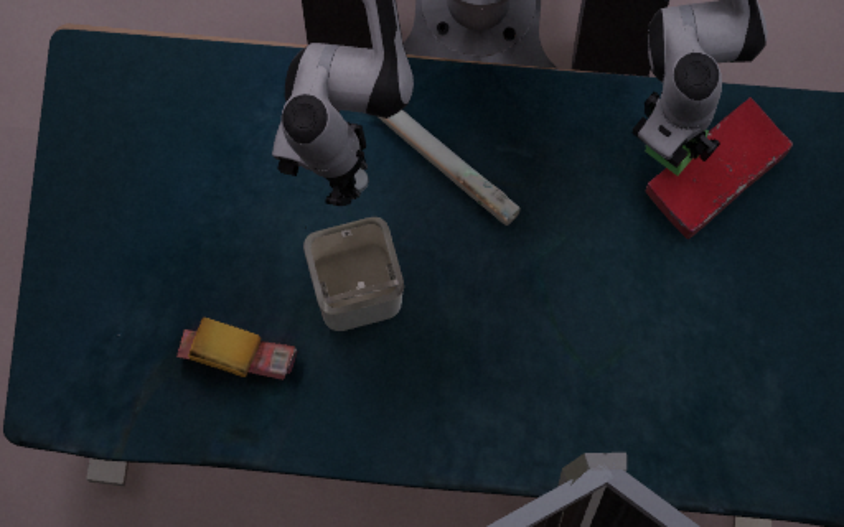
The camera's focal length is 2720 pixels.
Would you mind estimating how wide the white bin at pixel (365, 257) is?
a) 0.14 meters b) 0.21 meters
a
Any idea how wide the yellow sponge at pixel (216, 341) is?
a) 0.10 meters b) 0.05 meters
a
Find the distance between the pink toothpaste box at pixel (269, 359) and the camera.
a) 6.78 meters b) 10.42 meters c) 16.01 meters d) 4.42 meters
d
